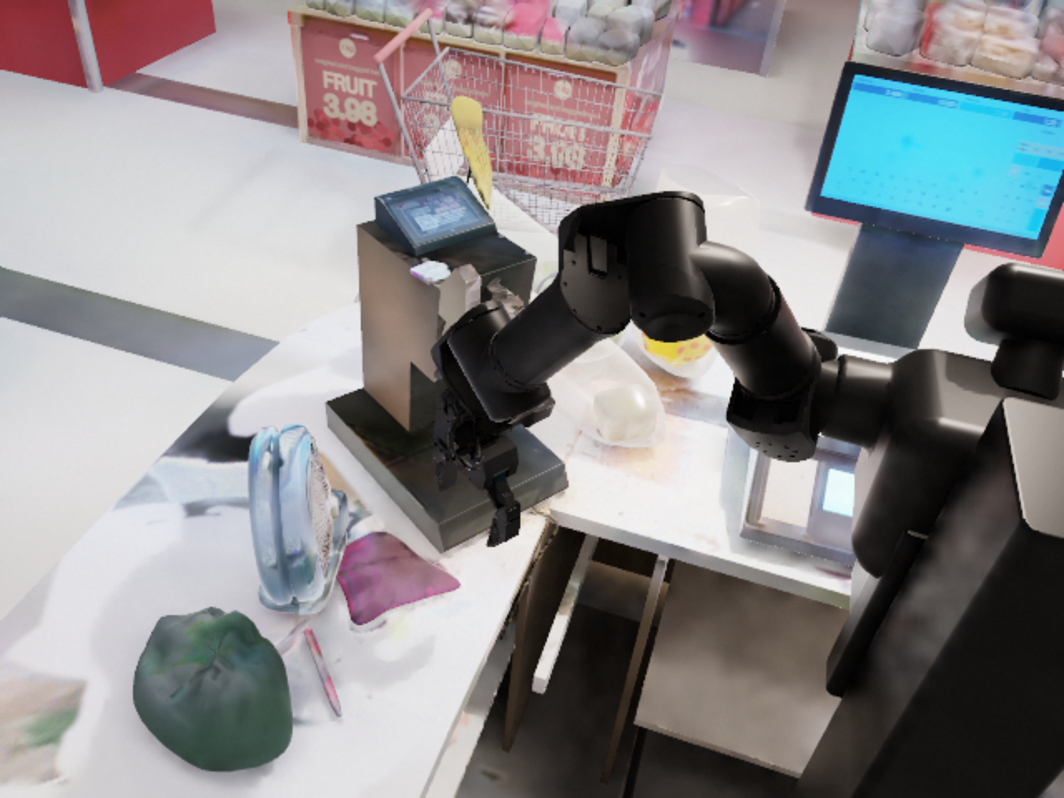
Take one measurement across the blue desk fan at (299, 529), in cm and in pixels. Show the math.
True span ≈ 26.8 cm
Edges: (292, 424), (306, 613)
Apparent span = √((306 − 292)² + (613 − 424)²) = 190 px
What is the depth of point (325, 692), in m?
1.180
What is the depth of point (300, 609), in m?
1.258
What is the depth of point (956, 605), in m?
0.786
